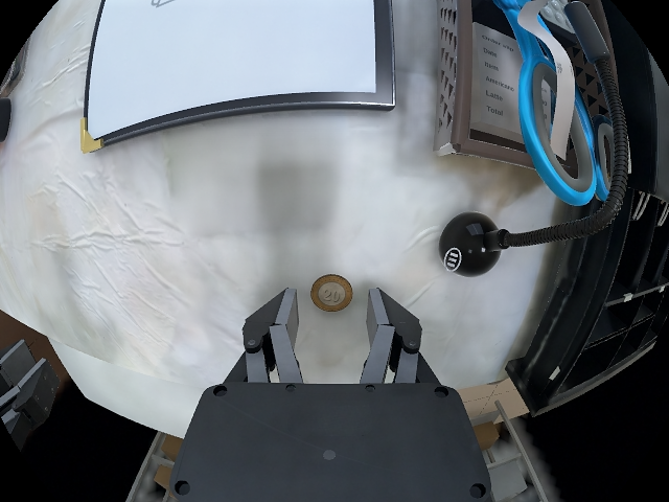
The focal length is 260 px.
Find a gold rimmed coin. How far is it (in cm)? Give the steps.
Position in the image: (340, 289)
Endpoints: (310, 292), (353, 292)
Size in pixels = 353 - 310 = 43 px
Real size: about 3.0 cm
Depth = focal length * real size / size in pixels = 260 * 3.0 / 43 = 18.1 cm
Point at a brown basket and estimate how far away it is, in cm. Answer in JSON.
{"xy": [479, 144], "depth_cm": 7.8}
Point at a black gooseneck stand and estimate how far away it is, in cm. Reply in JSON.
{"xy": [471, 247], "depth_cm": 14.0}
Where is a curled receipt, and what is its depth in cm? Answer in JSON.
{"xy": [562, 127], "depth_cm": 6.9}
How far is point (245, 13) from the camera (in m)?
0.102
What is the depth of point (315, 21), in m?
0.107
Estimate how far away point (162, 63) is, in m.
0.110
